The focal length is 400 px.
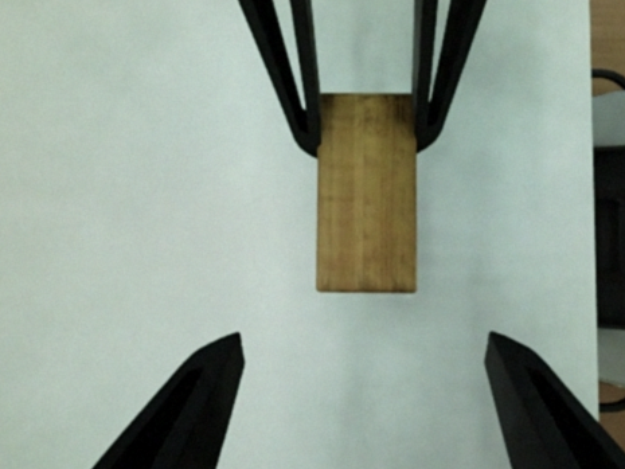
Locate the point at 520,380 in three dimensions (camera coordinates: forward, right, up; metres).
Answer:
(0.067, 0.036, -0.025)

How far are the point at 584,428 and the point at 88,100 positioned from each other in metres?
0.243

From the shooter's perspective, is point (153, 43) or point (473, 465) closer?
point (473, 465)

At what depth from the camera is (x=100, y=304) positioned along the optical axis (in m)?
0.218

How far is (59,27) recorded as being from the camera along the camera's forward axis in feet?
0.727

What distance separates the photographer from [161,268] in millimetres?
214

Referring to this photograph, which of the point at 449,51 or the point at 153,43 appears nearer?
the point at 449,51

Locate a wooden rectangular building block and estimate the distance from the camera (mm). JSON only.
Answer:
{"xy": [381, 246], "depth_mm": 116}

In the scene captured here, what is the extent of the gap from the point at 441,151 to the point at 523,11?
85mm

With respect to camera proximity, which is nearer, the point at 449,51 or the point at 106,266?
the point at 449,51

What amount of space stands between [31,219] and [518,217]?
24.3 cm

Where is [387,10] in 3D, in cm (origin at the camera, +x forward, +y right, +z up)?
(19.9, 4.0, 11.6)

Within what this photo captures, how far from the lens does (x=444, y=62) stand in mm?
103

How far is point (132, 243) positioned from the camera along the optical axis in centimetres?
21.6

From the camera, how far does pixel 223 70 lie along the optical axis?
210 mm

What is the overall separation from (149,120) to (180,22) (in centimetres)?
5.3

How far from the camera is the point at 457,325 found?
0.194 m

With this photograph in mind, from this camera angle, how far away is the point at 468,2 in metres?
0.084
